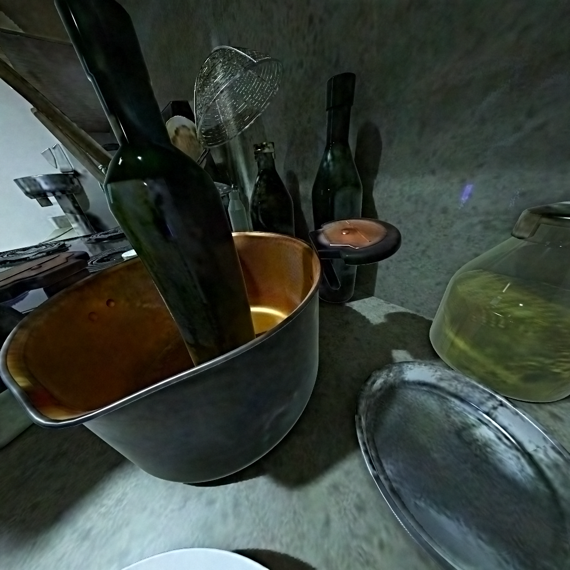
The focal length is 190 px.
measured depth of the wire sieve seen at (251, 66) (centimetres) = 18.0
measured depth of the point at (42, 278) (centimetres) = 14.7
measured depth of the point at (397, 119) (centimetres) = 20.7
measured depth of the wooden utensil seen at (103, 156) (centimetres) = 22.8
